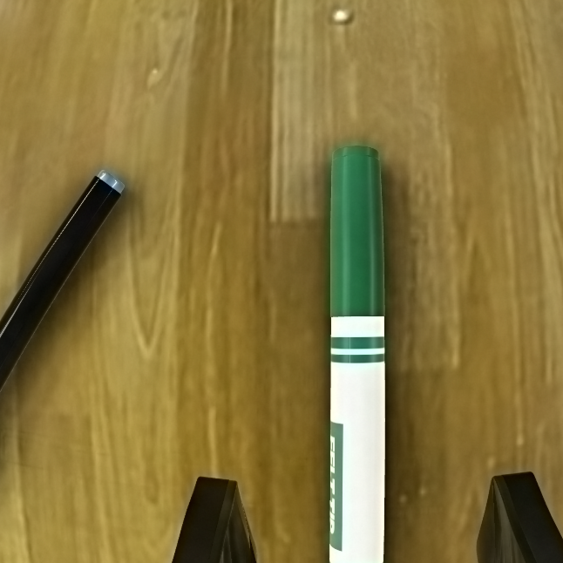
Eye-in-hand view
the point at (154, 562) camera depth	15.0 cm
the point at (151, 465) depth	15.3 cm
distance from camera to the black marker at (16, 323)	14.8 cm
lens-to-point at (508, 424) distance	14.6 cm
